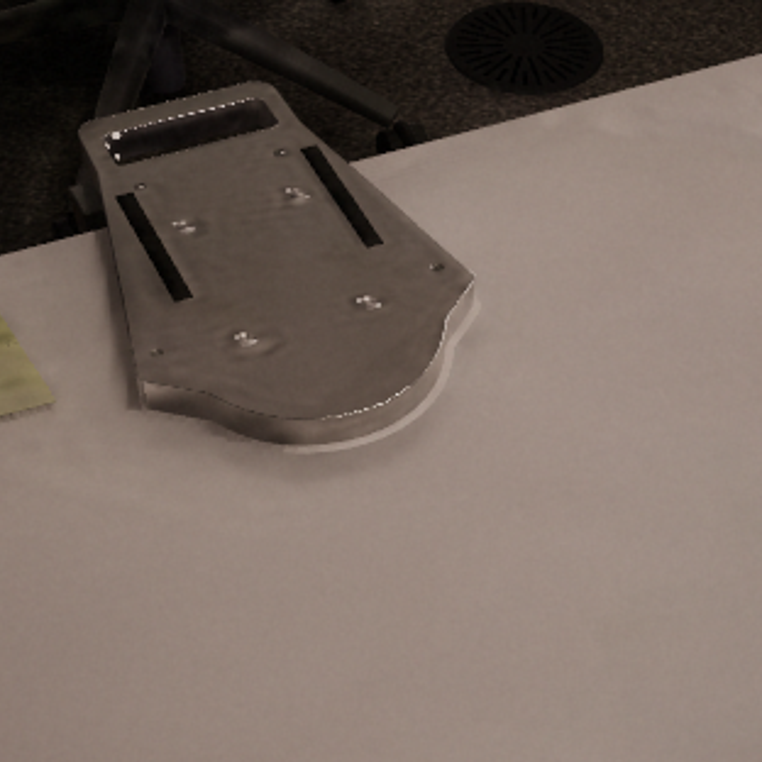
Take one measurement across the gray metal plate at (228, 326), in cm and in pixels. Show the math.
Physical span ~ 16.8 cm
Edges: (124, 315), (405, 214)
Span in the image = sqrt((405 - 124)**2 + (315 - 214)**2) = 299 px
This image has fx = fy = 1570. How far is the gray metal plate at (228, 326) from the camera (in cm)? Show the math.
Depth = focal length * physical span / span in the image = 1570 * 16.8 / 299 = 88.2 cm
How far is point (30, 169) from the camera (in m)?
1.911
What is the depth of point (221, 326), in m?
0.820
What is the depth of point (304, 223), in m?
0.877
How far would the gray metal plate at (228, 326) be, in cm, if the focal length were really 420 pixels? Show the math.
Depth = focal length * physical span / span in the image = 420 * 16.8 / 299 = 23.6 cm
